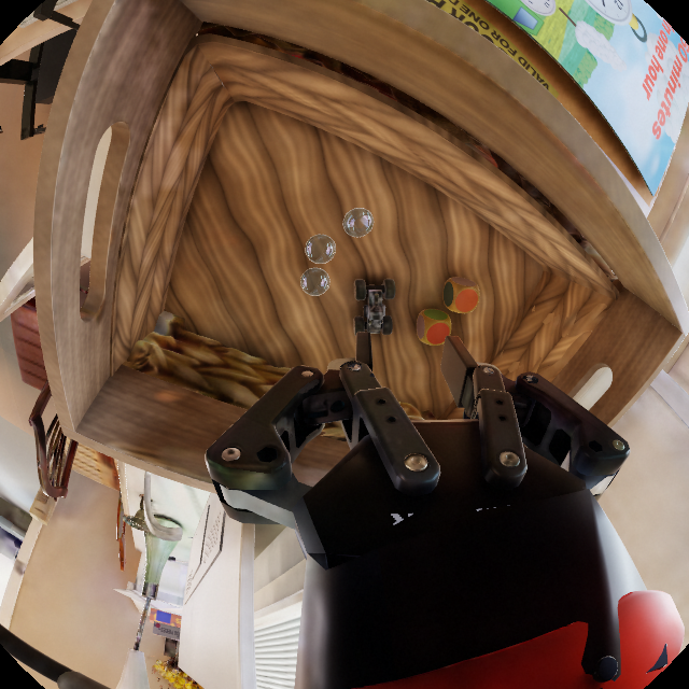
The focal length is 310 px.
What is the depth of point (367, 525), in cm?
6.1
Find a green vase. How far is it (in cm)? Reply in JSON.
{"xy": [154, 548], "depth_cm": 66.1}
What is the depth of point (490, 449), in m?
0.075
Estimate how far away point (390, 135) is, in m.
0.117
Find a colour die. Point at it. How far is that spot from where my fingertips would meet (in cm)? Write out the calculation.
Where the fingertips would meet: pixel (406, 349), depth ≈ 16.9 cm
Colour die: pixel (435, 324), depth ≈ 19.8 cm
Forward = object depth - fingertip depth = 19.8 - 16.9 = 2.9 cm
Right of the fingertips ≈ 2.5 cm
Down from the fingertips ≈ -1.5 cm
Total distance = √(forward² + right² + down²) = √(2.9² + 2.5² + (-1.5)²) = 4.1 cm
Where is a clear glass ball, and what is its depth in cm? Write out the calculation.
Pixel: (317, 280)
Edges: (300, 282), (329, 282)
Span in pixels = 329 - 300 = 29 px
Actual span ≈ 1.7 cm
Distance = focal length × actual span / span in pixels = 310 × 1.7 / 29 = 18.2 cm
